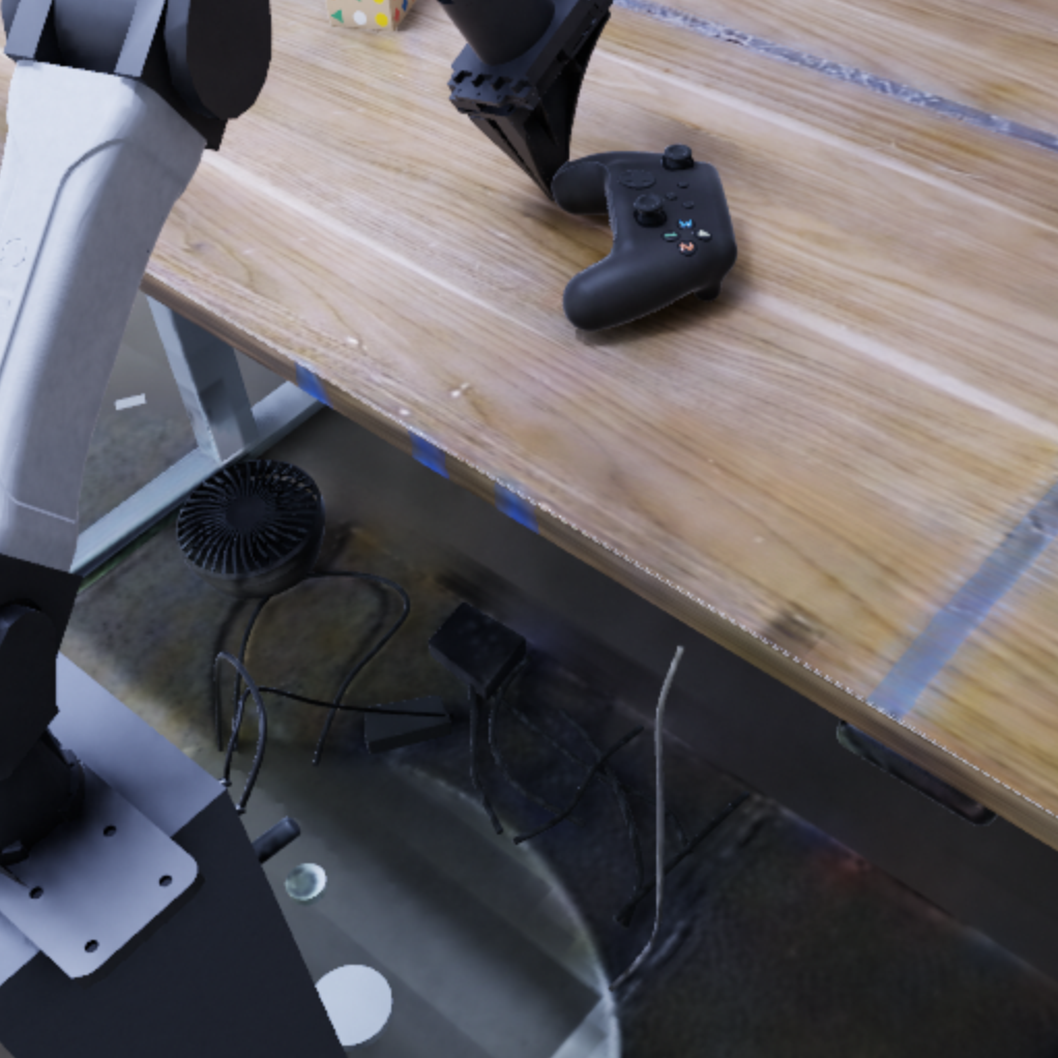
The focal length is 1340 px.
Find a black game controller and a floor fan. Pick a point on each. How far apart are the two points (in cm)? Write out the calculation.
Black game controller: pixel (661, 195), depth: about 82.9 cm
Floor fan: pixel (263, 516), depth: about 183.5 cm
Gap across the image: about 48.3 cm
Depth gap = 183.5 - 82.9 = 100.6 cm
Straight-line distance = sqrt(gap across the image^2 + depth gap^2) = sqrt(48.3^2 + 100.6^2) = 111.6 cm
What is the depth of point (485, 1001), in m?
1.468
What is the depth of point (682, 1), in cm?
108.2
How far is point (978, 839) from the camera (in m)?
1.564
